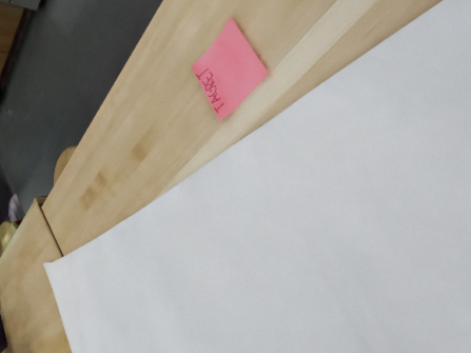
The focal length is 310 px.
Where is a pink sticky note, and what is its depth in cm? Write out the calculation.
Position in the image: (239, 74)
Opposite edges: (200, 85), (252, 49)
Span in pixels = sqrt((252 - 200)^2 + (85 - 49)^2) = 63 px
True span ≈ 7.1 cm
Depth = focal length * true span / span in pixels = 310 * 7.1 / 63 = 34.9 cm
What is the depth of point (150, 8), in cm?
174.0
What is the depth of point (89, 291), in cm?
55.2
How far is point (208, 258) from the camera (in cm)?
37.8
